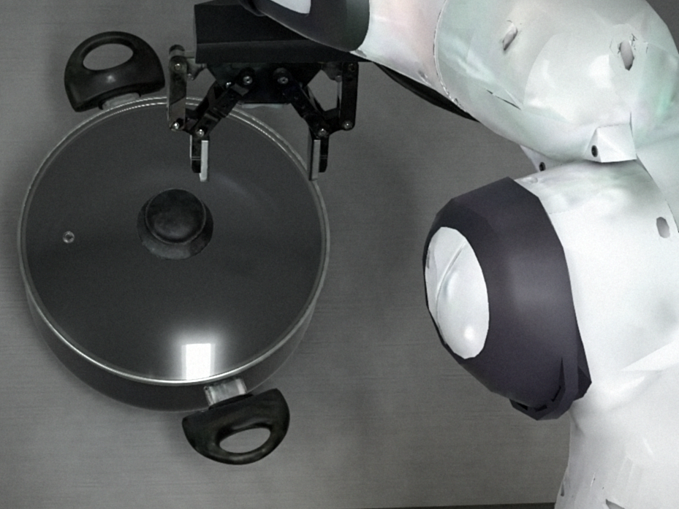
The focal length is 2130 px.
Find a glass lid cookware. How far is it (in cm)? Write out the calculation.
Location: (191, 311)
Endpoints: (19, 215), (327, 268)
Apparent size = √((327 − 19)² + (268 − 215)²) = 313 px
Physical size ≈ 24.6 cm
Distance = focal length × physical size ÷ apparent size = 2130 × 24.6 ÷ 313 = 167.4 cm
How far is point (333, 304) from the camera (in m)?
1.79
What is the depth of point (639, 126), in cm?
108.3
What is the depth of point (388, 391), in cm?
176.5
